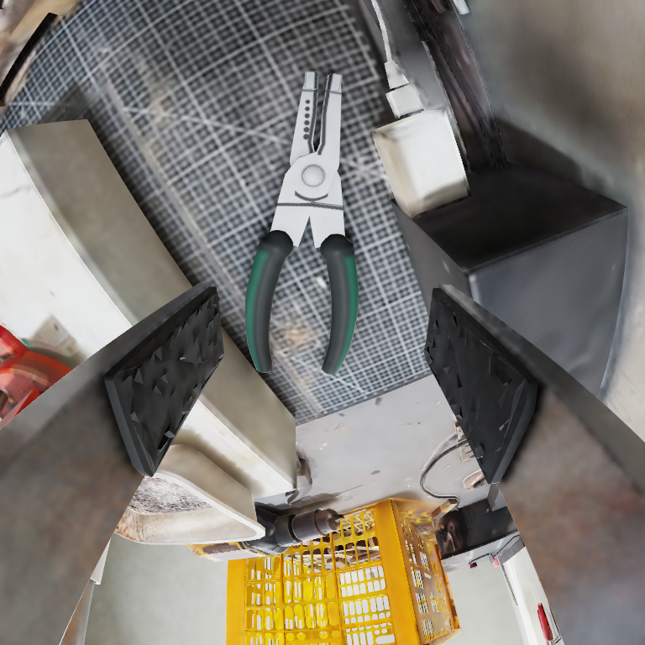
Centering the claw on the green handled pliers at (298, 196) means moving it 16 millimeters to the left and 37 millimeters up.
The left/right gap between the gripper fingers and the white power adapter at (441, 181) measures 53 millimeters to the right.
The surface at (460, 241) sits 119 millimeters from the camera.
The lateral correction needed for the surface at (460, 241) is to the right.
